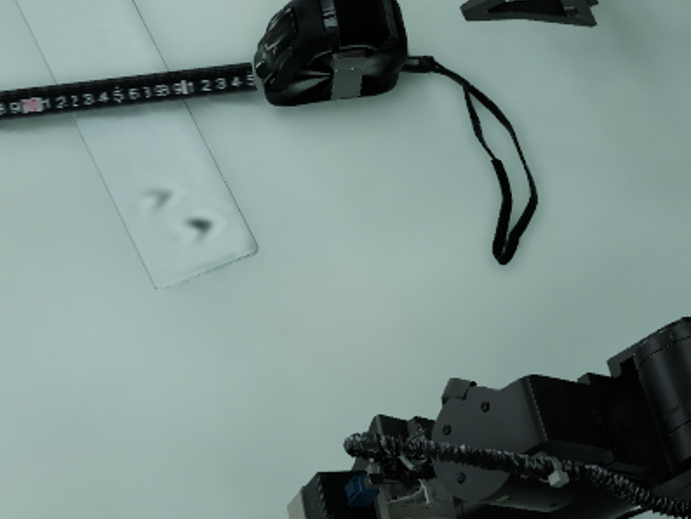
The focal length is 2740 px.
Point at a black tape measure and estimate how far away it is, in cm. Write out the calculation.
Location: (317, 61)
Endpoints: (256, 52), (406, 33)
Size in pixels = √((406 − 256)² + (52 − 33)²) = 151 px
Actual size ≈ 9.7 cm
Distance = focal length × actual size ÷ size in pixels = 2740 × 9.7 ÷ 151 = 176.0 cm
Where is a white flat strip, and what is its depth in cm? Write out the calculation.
Location: (150, 178)
Endpoints: (115, 207), (213, 159)
Size in pixels = √((213 − 115)² + (207 − 159)²) = 109 px
Actual size ≈ 7.1 cm
Distance = focal length × actual size ÷ size in pixels = 2740 × 7.1 ÷ 109 = 178.5 cm
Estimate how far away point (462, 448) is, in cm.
129.1
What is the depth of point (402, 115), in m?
1.754
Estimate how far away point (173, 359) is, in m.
1.670
